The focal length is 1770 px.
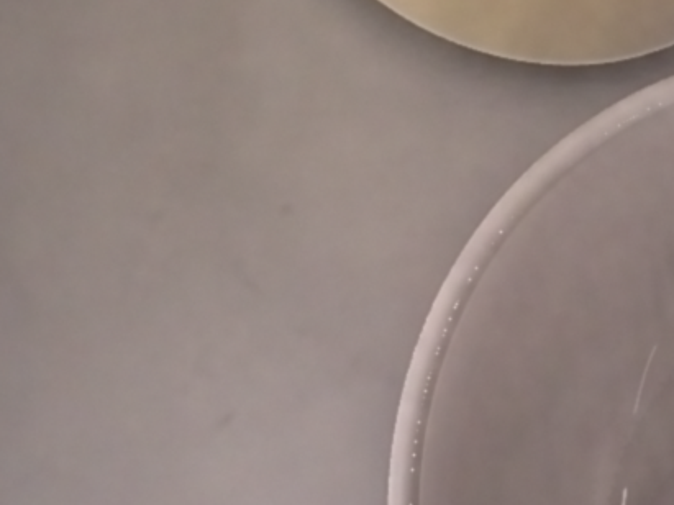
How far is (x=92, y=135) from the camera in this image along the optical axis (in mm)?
256

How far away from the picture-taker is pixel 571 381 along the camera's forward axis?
228 mm

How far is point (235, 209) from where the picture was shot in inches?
9.99

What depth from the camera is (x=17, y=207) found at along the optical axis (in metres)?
0.252

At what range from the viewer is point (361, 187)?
0.839 feet

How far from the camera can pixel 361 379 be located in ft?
0.808

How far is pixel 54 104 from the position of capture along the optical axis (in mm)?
257

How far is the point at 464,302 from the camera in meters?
0.193

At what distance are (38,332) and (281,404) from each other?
0.035 meters

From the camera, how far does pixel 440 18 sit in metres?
0.247

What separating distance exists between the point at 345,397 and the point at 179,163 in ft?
0.136

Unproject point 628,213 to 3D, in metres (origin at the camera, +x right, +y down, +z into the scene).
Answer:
(0.037, -0.005, 0.220)

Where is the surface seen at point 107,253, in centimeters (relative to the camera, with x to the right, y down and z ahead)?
(-3.2, 0.0, 25.0)

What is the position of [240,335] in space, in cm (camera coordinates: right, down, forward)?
(-1.3, 1.2, 24.7)
